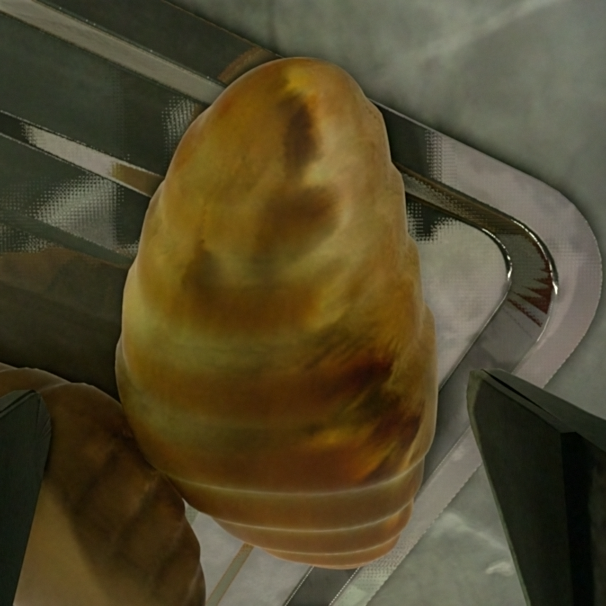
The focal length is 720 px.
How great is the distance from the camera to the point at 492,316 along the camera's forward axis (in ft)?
0.632

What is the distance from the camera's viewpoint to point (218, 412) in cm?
14.8

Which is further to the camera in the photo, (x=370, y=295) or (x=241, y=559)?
(x=241, y=559)

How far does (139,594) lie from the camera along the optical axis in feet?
0.520

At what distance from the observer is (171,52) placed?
0.476 feet

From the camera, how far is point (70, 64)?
0.158 meters

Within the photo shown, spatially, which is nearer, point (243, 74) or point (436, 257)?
point (243, 74)

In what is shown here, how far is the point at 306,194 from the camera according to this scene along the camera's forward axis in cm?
13.2

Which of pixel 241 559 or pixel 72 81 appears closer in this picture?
pixel 72 81

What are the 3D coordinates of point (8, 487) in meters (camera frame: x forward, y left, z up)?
(0.130, 0.053, -0.033)

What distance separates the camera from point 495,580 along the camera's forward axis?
25.3cm

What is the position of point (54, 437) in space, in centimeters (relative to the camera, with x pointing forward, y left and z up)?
(15.7, 5.5, -2.9)

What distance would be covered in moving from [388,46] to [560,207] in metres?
0.053

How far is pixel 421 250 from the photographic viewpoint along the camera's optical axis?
0.599 feet

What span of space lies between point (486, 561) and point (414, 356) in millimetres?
128

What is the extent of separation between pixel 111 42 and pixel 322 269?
6.5cm
